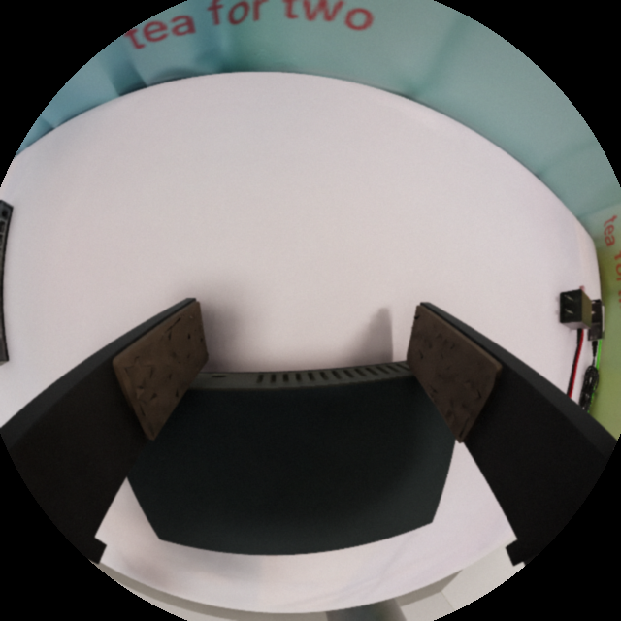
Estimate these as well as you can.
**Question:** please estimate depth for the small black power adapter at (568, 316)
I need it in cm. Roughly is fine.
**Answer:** 12

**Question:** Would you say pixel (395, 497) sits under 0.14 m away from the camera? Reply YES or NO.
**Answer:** YES

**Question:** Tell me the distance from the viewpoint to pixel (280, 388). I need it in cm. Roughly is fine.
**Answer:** 7

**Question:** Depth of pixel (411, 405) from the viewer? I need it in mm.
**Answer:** 79

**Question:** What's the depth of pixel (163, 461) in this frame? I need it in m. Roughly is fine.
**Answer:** 0.07

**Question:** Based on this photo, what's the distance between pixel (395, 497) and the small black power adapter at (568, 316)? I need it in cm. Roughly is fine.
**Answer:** 22

